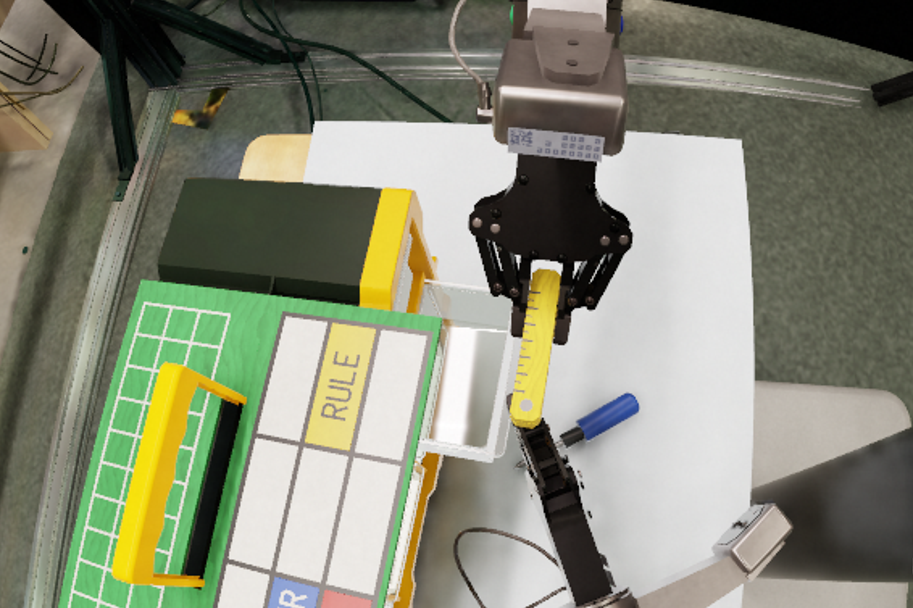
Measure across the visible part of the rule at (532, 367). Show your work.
Real size ≈ 9.4 cm
Endpoints: (523, 427), (549, 269)
Apparent size = √((549 - 523)² + (427 - 269)²) = 160 px
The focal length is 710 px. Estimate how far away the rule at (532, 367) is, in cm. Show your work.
Distance from the camera = focal length × real size / apparent size = 710 × 9.4 / 160 = 41.7 cm
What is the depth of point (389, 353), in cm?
37.4
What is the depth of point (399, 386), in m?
0.37
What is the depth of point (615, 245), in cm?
36.2
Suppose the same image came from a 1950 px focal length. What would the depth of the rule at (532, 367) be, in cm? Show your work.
Distance from the camera = focal length × real size / apparent size = 1950 × 9.4 / 160 = 114.6 cm
